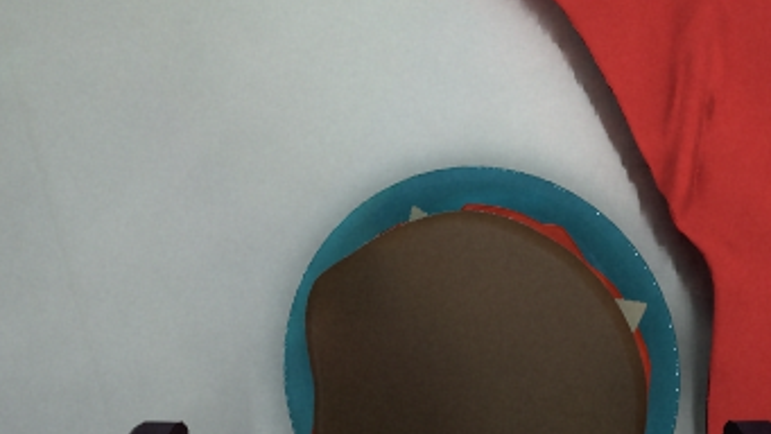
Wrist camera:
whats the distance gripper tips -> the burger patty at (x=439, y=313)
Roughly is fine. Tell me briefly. The distance separating the burger patty at (x=439, y=313) from the fingertips is 1 inch.
